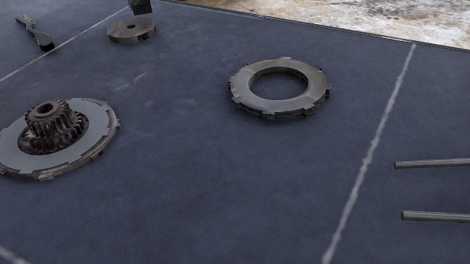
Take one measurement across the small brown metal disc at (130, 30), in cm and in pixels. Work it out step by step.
Real size ≈ 6.3 cm
Opposite edges: (108, 36), (155, 24)
Size in the image = √((155 - 108)² + (36 - 24)²) = 49 px
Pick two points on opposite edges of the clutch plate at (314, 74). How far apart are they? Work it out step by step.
Real size ≈ 9.8 cm
Opposite edges: (231, 92), (326, 79)
Size in the image = √((326 - 231)² + (92 - 79)²) = 96 px
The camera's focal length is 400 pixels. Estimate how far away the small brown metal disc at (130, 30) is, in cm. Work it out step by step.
Depth = focal length · real size / size in the image = 400 · 6.3 / 49 = 51.4 cm
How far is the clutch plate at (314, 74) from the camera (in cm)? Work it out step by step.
Depth = focal length · real size / size in the image = 400 · 9.8 / 96 = 40.8 cm
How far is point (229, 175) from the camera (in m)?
0.32
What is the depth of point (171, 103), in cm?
40.9
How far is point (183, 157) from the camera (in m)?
0.34
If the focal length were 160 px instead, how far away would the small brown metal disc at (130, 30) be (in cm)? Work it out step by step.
Depth = focal length · real size / size in the image = 160 · 6.3 / 49 = 20.6 cm
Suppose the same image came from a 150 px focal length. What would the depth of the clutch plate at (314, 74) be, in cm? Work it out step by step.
Depth = focal length · real size / size in the image = 150 · 9.8 / 96 = 15.3 cm
